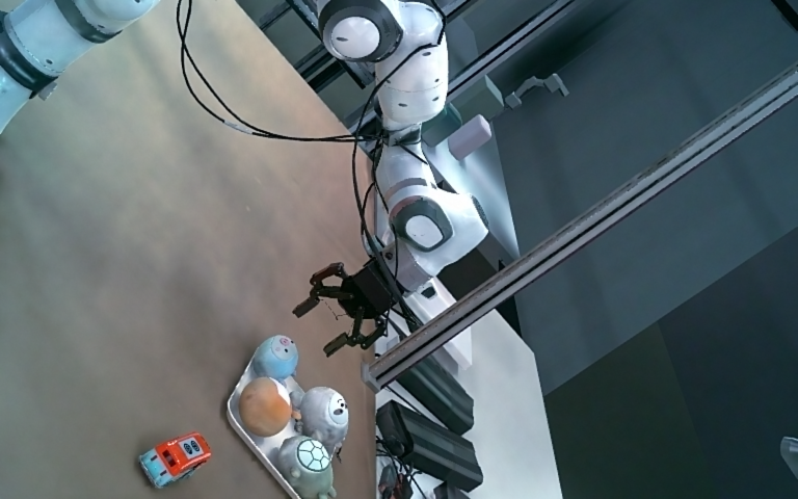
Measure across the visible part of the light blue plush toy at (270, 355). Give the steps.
True size ≈ 7.5 cm
Opposite edges: (256, 350), (296, 366)
Size in pixels = √((296 − 256)² + (366 − 350)²) = 43 px
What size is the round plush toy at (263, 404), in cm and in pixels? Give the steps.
True size ≈ 9.2 cm
Opposite edges: (249, 382), (280, 431)
Size in pixels = √((280 − 249)² + (431 − 382)²) = 58 px
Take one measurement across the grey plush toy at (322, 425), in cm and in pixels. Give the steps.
True size ≈ 9.6 cm
Opposite edges: (294, 430), (348, 422)
Size in pixels = √((348 − 294)² + (430 − 422)²) = 55 px
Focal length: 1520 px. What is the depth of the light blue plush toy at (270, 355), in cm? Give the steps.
Distance from the camera = focal length × true size ÷ size in pixels = 1520 × 7.5 ÷ 43 = 265.1 cm
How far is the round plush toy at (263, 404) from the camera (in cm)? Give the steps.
Distance from the camera = focal length × true size ÷ size in pixels = 1520 × 9.2 ÷ 58 = 241.1 cm
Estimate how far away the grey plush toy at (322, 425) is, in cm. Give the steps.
Distance from the camera = focal length × true size ÷ size in pixels = 1520 × 9.6 ÷ 55 = 265.3 cm
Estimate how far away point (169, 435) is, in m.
2.210
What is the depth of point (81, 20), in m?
2.130
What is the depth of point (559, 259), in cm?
294.0
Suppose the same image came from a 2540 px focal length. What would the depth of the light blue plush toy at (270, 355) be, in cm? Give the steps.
Distance from the camera = focal length × true size ÷ size in pixels = 2540 × 7.5 ÷ 43 = 443.0 cm
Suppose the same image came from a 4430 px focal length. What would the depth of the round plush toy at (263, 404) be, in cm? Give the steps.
Distance from the camera = focal length × true size ÷ size in pixels = 4430 × 9.2 ÷ 58 = 702.7 cm
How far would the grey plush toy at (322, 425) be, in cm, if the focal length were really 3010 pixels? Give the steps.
Distance from the camera = focal length × true size ÷ size in pixels = 3010 × 9.6 ÷ 55 = 525.4 cm
